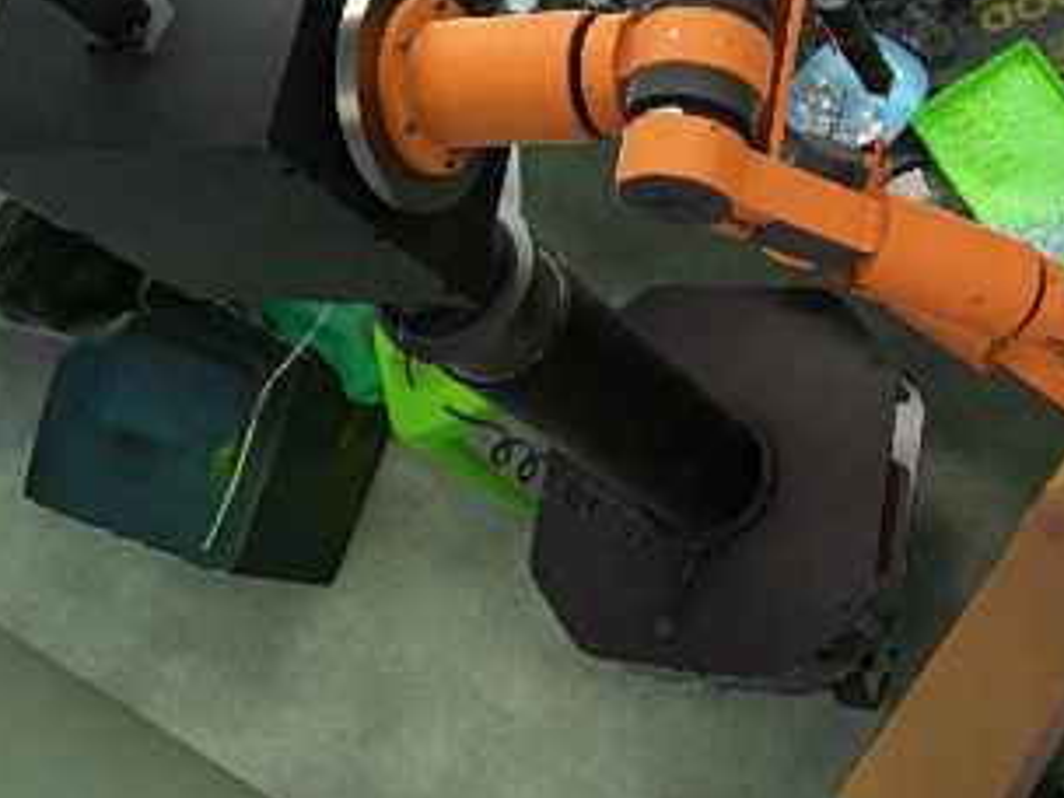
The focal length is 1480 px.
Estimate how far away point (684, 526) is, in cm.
185.8
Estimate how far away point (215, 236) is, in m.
1.07
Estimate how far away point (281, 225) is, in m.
1.02
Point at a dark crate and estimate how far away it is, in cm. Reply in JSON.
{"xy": [134, 421], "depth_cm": 244.8}
